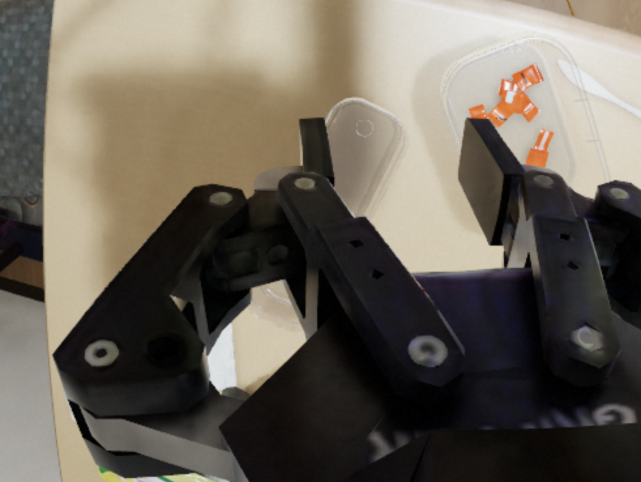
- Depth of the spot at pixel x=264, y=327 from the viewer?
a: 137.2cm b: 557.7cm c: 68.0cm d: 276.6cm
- c
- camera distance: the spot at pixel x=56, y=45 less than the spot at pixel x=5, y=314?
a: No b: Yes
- b
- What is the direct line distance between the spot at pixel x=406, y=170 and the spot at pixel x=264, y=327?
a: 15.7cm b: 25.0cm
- b
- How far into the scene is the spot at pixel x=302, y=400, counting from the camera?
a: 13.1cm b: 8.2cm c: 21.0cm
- b
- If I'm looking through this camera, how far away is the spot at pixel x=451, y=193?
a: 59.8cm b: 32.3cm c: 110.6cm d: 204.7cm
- a
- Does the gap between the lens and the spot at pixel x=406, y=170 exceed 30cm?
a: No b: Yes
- b
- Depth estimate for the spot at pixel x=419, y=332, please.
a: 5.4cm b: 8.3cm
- b
